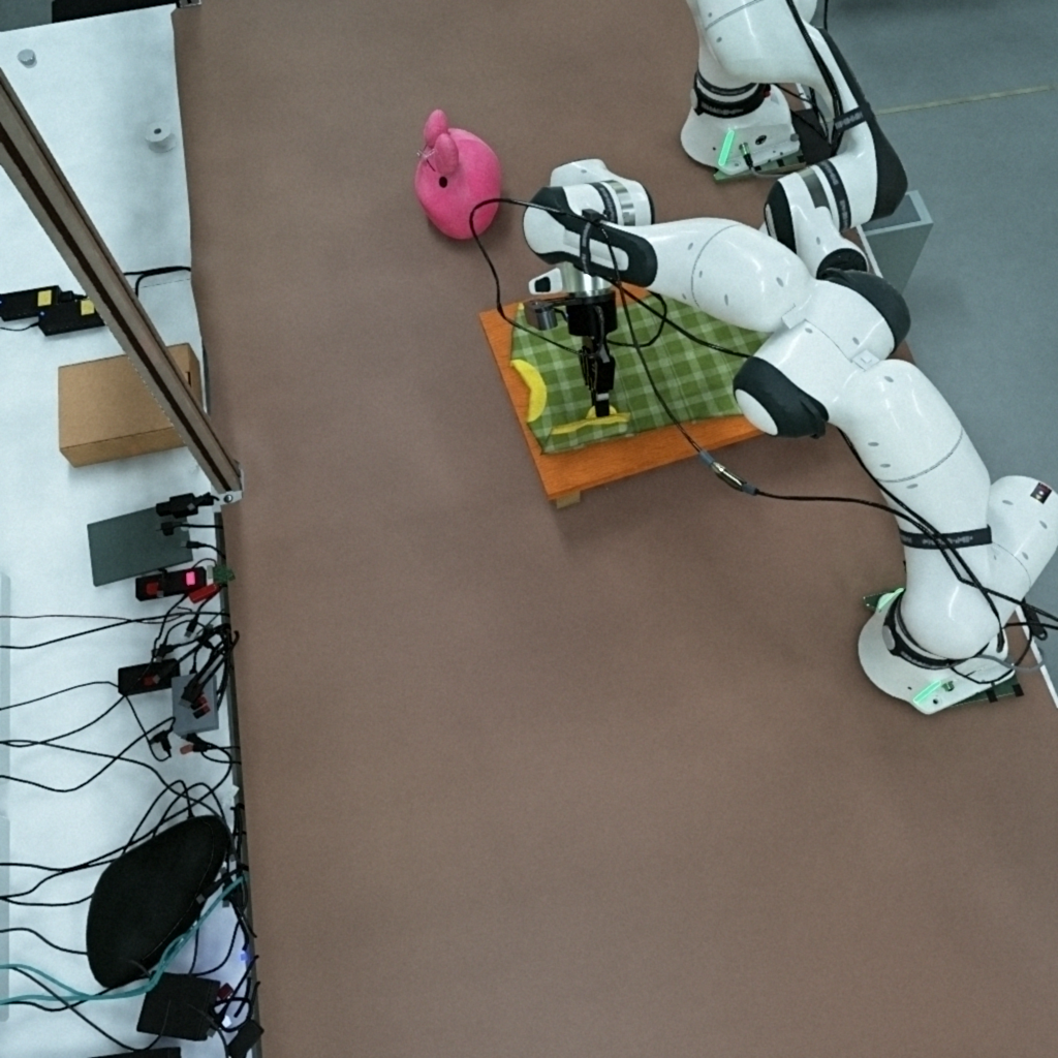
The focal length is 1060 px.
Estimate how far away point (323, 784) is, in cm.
153.7
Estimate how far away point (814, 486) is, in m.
1.714
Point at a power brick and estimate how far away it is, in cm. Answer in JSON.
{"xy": [59, 315], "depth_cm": 189.1}
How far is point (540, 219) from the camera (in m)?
1.377
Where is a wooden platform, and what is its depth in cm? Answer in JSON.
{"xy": [646, 446], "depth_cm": 164.2}
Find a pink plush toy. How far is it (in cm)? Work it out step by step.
Location: (449, 198)
Edges: (426, 213), (477, 137)
Span in the image = √((477 - 426)² + (213 - 137)²) = 92 px
Actual span ≈ 16.0 cm
Depth = focal length × actual span / span in the image = 1060 × 16.0 / 92 = 184.3 cm
